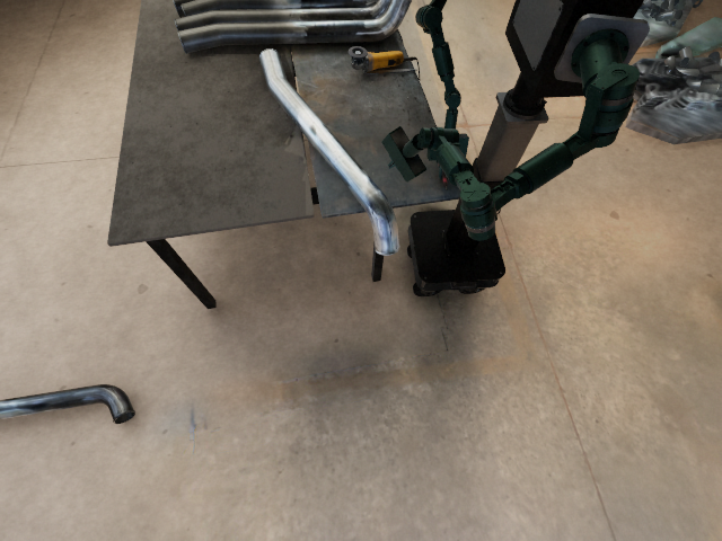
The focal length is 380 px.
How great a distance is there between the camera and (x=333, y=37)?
1.995 meters

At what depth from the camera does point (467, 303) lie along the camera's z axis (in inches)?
93.68

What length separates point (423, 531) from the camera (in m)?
1.839

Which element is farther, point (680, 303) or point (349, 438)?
point (680, 303)

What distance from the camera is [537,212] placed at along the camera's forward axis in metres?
2.717

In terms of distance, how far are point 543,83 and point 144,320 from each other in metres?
2.342

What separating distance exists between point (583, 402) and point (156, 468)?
229.3 cm

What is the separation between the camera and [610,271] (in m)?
2.507

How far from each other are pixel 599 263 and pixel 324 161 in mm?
1984

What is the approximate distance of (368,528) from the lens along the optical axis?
1.843 meters

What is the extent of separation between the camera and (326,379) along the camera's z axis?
215.9 cm

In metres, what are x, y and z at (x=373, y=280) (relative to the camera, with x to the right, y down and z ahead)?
(0.082, 0.060, 2.416)

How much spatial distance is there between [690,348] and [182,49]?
10.912 ft

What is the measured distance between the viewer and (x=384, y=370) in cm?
218.5

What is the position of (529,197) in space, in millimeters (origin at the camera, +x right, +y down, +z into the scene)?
(1219, -526, 2776)

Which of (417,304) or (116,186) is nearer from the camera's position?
(116,186)

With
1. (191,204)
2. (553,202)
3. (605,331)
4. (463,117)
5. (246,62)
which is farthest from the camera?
(463,117)
